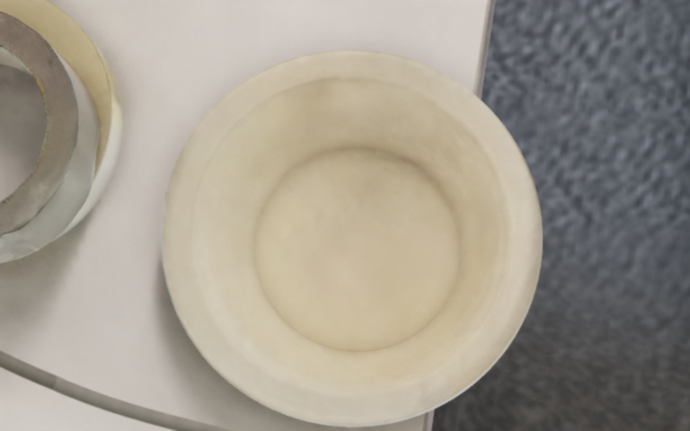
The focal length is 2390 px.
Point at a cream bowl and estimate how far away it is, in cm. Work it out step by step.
Position in the image: (395, 190)
Opposite edges: (161, 238), (542, 238)
Size in the image = 542 - 161 = 381 px
Real size ≈ 16.0 cm
Distance from the camera = focal length · real size / size in the image = 2390 · 16.0 / 381 = 100.4 cm
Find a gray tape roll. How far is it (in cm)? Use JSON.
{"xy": [35, 226], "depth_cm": 98.7}
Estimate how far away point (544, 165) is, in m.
1.781
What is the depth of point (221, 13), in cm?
105.9
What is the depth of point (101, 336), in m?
1.040
